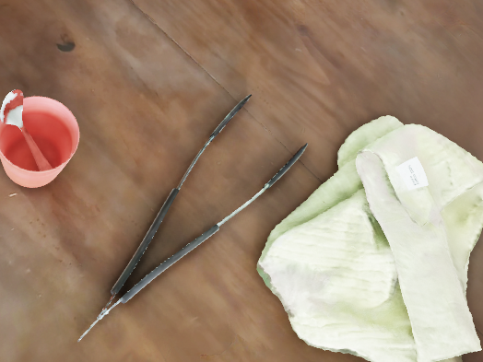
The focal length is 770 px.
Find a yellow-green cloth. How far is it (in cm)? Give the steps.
Position in the image: (363, 235)
Edge pixels: (365, 359), (385, 117)
Span in the image = √((385 - 365)² + (359 - 117)²) = 243 px
Real span ≈ 28.1 cm
Distance = focal length · real span / span in the image = 770 · 28.1 / 243 = 89.0 cm
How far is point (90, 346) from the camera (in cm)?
73.5
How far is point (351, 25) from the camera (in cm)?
98.3
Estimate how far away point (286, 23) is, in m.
0.95
